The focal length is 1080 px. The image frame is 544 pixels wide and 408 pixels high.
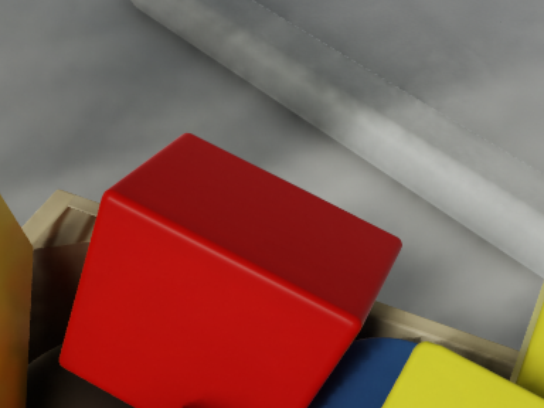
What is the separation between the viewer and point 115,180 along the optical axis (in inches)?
12.02

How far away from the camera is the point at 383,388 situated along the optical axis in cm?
16.2

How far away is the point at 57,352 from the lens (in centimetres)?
17.4

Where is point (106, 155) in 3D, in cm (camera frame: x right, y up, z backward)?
(-4.8, 1.4, -31.5)

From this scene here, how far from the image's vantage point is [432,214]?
318 millimetres

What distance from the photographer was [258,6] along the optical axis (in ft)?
1.246

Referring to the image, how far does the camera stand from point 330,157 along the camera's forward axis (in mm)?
334

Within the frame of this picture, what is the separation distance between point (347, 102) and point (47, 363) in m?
0.185

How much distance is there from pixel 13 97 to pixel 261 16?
0.091 meters

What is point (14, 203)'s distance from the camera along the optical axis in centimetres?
28.8

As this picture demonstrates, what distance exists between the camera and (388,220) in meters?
0.312

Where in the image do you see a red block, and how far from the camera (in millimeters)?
[224,281], 146 millimeters

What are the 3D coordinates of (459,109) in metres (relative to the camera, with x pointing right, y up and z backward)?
(0.057, 0.029, -0.350)
